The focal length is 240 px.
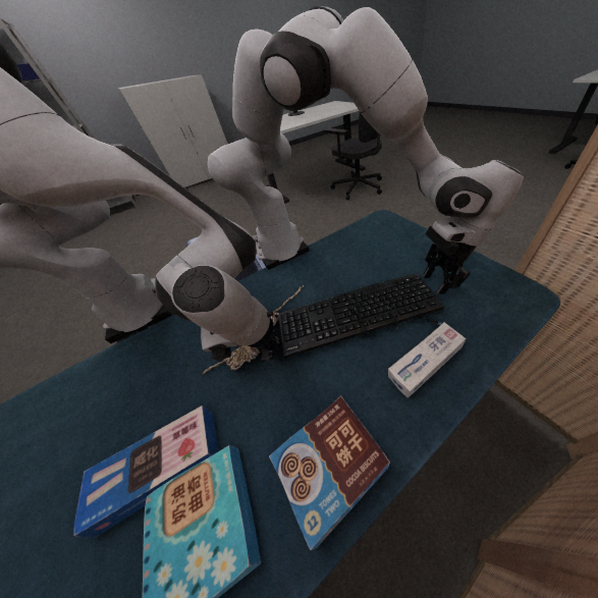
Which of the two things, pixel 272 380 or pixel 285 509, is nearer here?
pixel 285 509

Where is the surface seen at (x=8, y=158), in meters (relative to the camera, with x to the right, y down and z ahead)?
(-0.302, -0.158, 0.291)

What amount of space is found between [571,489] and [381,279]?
2.774ft

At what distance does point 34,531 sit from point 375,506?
1.983ft

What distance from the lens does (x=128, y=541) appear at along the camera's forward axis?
1.675ft

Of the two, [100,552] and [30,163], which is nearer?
[30,163]

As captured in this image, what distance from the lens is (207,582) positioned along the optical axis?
40.7 cm

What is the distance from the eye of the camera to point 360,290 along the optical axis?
2.311ft

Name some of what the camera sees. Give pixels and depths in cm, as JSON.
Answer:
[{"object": "white toothpaste box", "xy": [411, 375], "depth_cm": 50.0}, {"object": "black keyboard", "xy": [335, 318], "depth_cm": 66.9}]

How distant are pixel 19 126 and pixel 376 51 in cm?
45.2

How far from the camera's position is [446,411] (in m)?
0.477

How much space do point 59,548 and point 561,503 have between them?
1163 mm

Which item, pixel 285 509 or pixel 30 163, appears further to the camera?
pixel 285 509

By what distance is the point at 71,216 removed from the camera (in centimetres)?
59.4

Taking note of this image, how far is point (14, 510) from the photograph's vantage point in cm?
59.7

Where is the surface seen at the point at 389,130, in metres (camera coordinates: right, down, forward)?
(0.171, -0.313, 0.378)

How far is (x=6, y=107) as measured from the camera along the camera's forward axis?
27.9 cm

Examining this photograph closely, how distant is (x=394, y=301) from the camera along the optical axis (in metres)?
0.643
